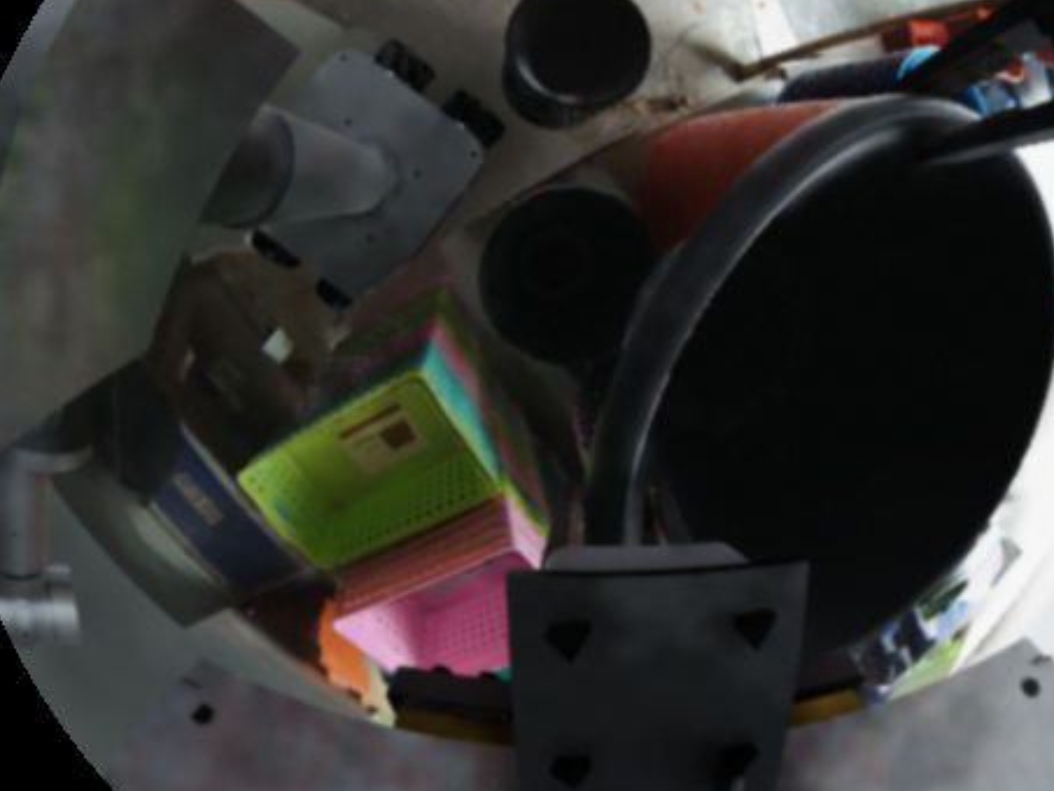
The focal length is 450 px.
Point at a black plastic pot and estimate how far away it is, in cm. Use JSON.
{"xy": [572, 306], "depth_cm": 90.0}
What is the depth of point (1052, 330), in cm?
16.6
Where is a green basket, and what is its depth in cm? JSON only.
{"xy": [381, 446], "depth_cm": 49.5}
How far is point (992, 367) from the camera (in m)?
0.21
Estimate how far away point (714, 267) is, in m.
0.11
